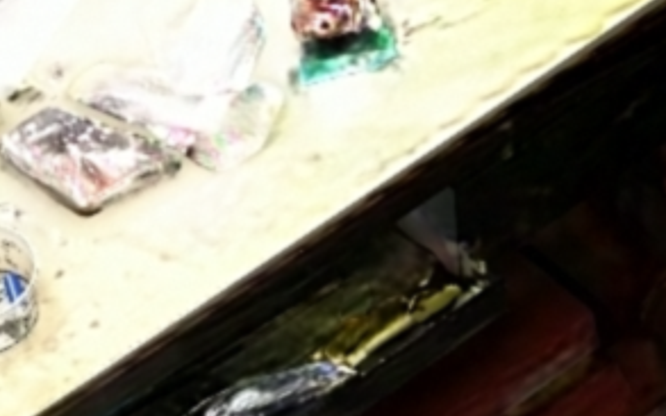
the flat rectangular package at (78, 173) range from camera ... 6.8 ft
depth at pixel (651, 67) ... 7.5 ft
pixel (198, 5) camera depth ... 7.3 ft
pixel (232, 221) depth estimate ... 6.7 ft
pixel (298, 337) depth estimate ... 7.0 ft
d(pixel (298, 337), the flat rectangular package at (78, 173)) ... 0.9 ft
depth of pixel (260, 157) ... 6.9 ft
straight-line distance pixel (260, 157) to pixel (651, 67) ... 1.4 ft
